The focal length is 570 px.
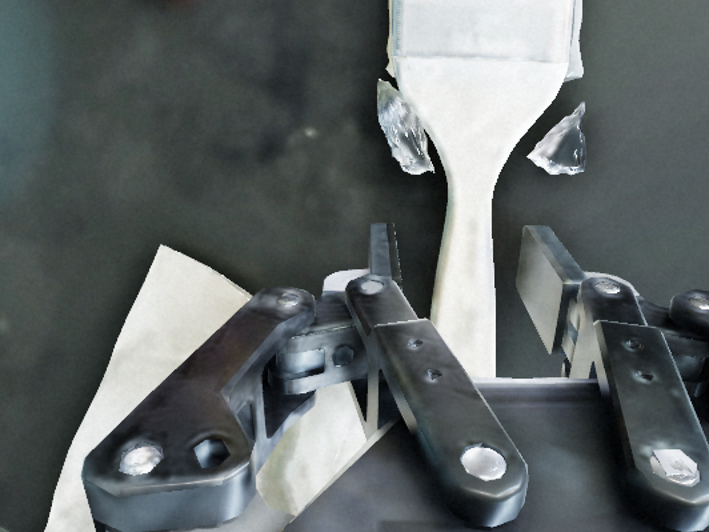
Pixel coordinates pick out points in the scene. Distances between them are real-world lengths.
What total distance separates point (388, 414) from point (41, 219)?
0.14 m

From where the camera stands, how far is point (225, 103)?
0.17m

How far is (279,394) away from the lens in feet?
0.42

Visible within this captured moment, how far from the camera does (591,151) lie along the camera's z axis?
17.4 centimetres

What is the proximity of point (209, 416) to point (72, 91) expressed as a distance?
129mm

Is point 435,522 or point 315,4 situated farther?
point 315,4

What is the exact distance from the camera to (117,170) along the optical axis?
0.582 feet

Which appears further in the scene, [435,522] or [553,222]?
[553,222]

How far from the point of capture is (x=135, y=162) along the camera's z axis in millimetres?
177

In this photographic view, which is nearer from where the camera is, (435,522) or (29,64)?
(435,522)

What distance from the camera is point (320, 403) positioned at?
0.17 m

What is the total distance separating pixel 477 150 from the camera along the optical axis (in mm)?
161

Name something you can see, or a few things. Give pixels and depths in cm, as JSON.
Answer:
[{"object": "paintbrush", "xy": [472, 19], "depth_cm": 15.2}]

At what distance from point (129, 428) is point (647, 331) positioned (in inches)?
3.53

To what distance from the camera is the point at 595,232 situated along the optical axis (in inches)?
7.10

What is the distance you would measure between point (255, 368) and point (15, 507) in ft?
0.52

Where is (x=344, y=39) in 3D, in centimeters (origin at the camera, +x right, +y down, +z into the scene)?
(-0.3, -6.8, 16.7)

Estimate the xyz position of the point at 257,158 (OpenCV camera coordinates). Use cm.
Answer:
(-3.0, -3.4, 17.6)
